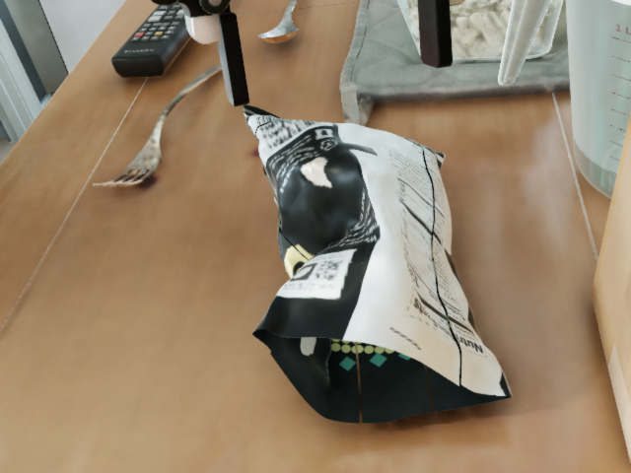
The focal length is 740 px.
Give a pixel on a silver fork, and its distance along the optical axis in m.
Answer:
[153, 158], 0.502 m

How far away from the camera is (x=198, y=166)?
0.492 meters

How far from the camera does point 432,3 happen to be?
0.322 m

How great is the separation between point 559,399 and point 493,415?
0.093ft

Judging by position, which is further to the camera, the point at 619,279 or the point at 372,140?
the point at 372,140

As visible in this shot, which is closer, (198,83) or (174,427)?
(174,427)

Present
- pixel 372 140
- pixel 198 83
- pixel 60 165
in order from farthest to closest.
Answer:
pixel 198 83, pixel 60 165, pixel 372 140

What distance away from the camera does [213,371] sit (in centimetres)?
34.9

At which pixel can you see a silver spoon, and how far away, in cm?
[281, 30], 63.0 cm

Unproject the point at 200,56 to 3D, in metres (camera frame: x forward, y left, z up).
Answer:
(0.624, 0.097, 0.152)

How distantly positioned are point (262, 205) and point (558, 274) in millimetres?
176

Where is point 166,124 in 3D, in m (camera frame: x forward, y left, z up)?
(0.542, 0.109, 0.082)

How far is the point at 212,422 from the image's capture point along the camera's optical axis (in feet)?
1.071

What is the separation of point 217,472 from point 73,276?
169 millimetres

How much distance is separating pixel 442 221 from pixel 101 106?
33.7 cm

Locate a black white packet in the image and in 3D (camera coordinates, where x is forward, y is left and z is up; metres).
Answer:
(365, 204), at (0.313, -0.021, 0.014)

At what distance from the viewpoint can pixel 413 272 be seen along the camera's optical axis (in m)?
0.303

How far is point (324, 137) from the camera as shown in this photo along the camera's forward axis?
34.6cm

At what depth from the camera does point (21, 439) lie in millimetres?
336

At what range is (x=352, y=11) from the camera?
2.122ft
